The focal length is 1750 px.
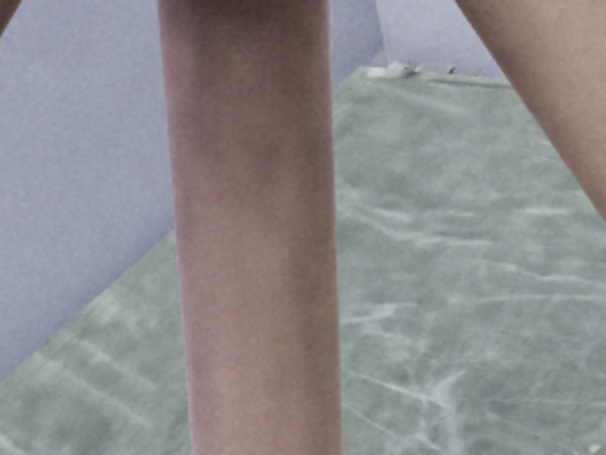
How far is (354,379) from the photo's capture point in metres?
0.724

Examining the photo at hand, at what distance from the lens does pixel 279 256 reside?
7.73 inches

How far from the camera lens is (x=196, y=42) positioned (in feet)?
0.608

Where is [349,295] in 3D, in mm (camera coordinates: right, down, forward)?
(21, 30, 781)

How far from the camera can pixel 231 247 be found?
19.6 cm

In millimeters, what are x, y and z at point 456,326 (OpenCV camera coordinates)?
(65, 42, 743)

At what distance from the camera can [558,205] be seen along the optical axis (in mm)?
811

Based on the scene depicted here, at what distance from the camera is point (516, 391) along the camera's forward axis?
69.4 cm

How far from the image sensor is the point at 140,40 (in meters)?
0.846

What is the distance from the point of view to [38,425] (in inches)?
29.25

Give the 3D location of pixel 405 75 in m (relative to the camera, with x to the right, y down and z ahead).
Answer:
(0.056, -0.084, 0.965)

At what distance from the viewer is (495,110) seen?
0.907m
